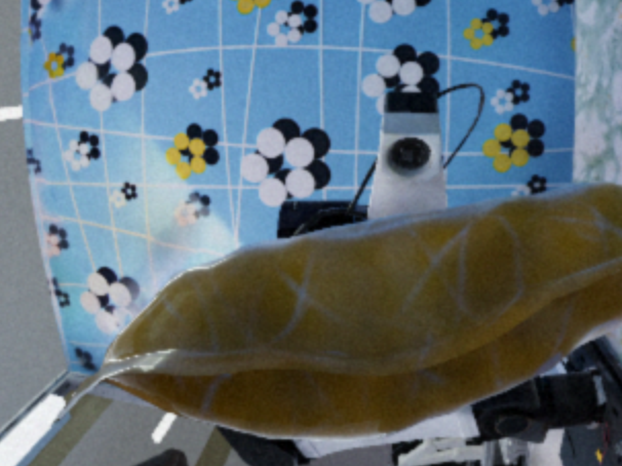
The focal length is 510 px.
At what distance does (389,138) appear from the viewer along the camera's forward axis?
0.250 metres

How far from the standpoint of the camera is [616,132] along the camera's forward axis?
471mm

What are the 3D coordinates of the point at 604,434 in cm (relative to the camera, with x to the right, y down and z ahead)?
(28.8, 22.0, 44.2)

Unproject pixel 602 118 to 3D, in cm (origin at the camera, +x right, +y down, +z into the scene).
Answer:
(33.4, -12.7, 51.0)

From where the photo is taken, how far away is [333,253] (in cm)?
6.2

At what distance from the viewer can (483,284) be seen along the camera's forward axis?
0.184 feet

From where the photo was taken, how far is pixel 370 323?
0.057 meters

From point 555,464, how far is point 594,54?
61.3 cm

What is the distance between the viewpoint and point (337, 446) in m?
0.536

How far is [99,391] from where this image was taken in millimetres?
990

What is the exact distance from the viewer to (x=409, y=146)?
256mm

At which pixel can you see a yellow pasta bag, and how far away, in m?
(512, 315), 0.048 m
